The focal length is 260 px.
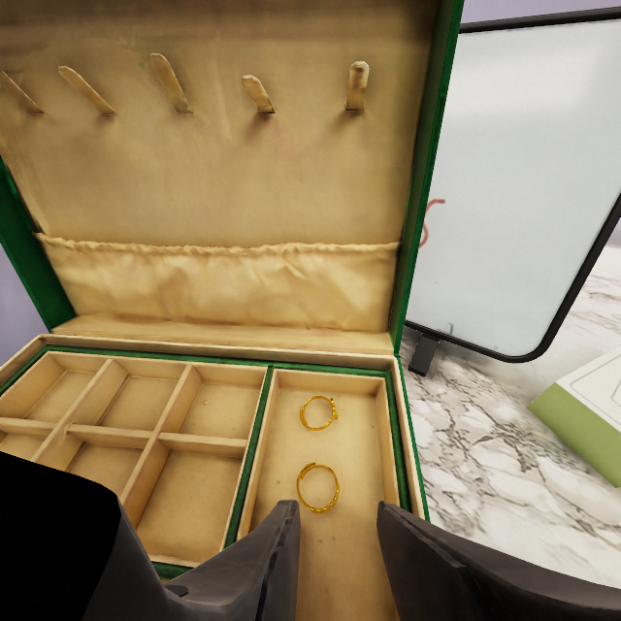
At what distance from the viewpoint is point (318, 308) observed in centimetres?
15.6

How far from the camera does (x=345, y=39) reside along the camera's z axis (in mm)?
107

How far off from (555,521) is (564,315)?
0.12m

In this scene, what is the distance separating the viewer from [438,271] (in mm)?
201

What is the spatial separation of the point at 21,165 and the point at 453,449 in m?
0.30

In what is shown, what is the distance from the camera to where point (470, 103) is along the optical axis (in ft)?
0.59

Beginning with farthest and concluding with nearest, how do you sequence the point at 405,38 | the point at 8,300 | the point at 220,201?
the point at 8,300
the point at 220,201
the point at 405,38

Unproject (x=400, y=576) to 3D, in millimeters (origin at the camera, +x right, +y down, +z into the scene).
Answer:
(26, 77, 74)

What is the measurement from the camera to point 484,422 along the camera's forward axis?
176 millimetres

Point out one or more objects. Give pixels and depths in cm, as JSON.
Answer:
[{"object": "gold ring", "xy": [320, 510], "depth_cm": 11.1}]

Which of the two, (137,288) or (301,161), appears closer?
(301,161)

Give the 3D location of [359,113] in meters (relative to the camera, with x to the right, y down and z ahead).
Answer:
(0.022, -0.091, 0.118)

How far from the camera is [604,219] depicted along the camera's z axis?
0.15 meters

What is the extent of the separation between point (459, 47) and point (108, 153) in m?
0.24

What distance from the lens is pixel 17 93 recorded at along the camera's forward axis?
0.400 feet

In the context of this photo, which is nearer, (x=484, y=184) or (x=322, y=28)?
(x=322, y=28)

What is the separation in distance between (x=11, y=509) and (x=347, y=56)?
156 millimetres

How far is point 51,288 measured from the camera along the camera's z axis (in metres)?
0.17
